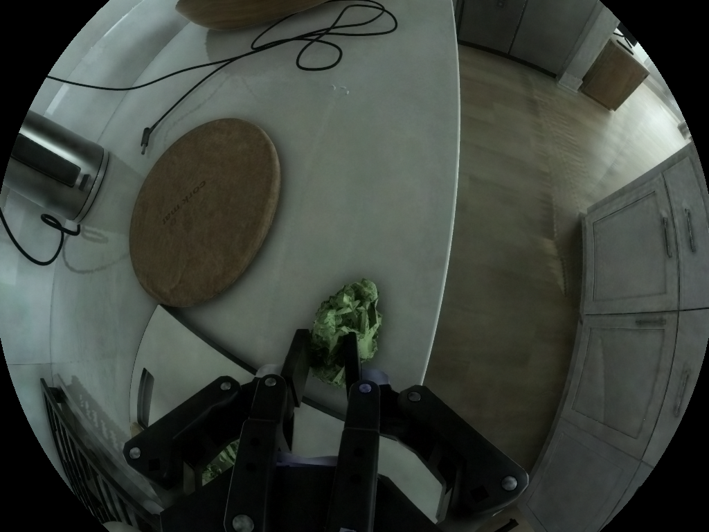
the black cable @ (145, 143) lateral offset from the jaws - 0.26 metres left
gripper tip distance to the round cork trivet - 0.13 metres
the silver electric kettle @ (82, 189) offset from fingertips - 0.37 metres left, 0.12 metres up, 0.11 metres forward
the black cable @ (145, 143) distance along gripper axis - 0.15 metres
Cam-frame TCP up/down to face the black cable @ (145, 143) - Up
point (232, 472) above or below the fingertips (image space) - Below
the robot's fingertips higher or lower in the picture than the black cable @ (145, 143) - Lower
